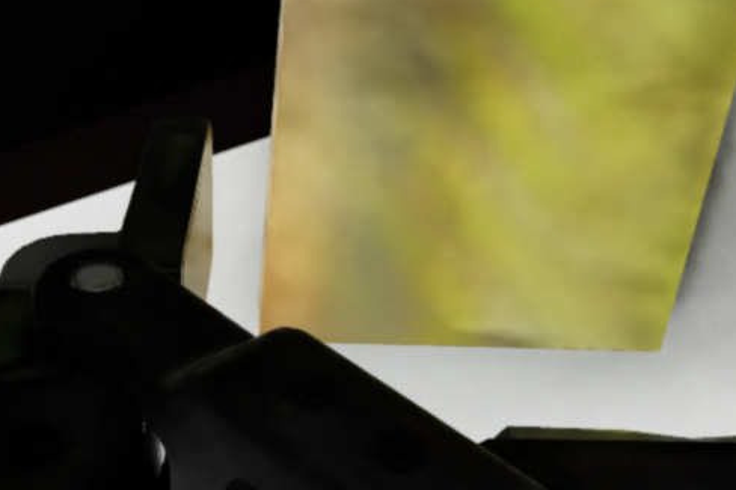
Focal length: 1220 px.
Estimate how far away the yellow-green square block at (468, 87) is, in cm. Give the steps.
Actual size ≈ 7.5 cm
Edge pixels: (276, 73), (729, 107)
Apparent size = √((729 − 276)² + (107 − 73)²) = 454 px
Distance from the camera = focal length × actual size / apparent size = 1220 × 7.5 / 454 = 20.2 cm
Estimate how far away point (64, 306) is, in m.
0.108
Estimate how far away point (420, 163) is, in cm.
20.9
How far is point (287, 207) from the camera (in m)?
0.215
